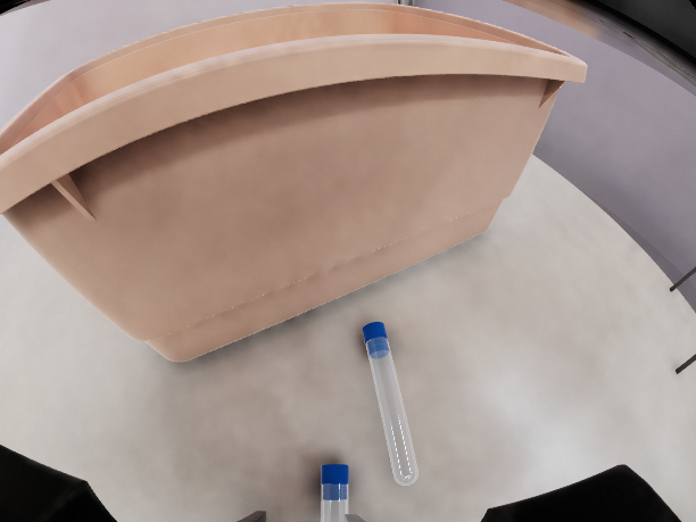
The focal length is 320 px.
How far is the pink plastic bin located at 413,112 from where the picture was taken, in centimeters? 10.5 centimeters.
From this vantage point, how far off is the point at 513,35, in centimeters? 15.6 centimeters.
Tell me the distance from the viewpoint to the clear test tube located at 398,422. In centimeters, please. 13.4 centimeters.
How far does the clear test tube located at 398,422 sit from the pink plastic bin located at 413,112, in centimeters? 13.0 centimeters.
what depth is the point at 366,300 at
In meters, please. 0.194 meters.
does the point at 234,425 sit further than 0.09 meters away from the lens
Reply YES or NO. YES.
